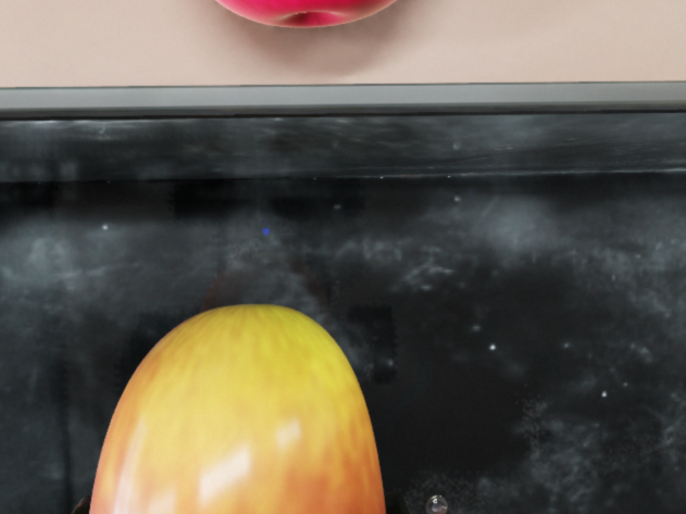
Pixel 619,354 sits 0.205 meters from the camera.
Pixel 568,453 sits 0.207 meters from the camera.
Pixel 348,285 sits 0.195 meters from the camera.
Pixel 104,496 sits 0.112 meters from the camera.
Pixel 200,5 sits 0.185 meters from the camera.
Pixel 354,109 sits 0.090 meters from the camera.
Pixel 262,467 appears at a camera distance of 0.107 meters.
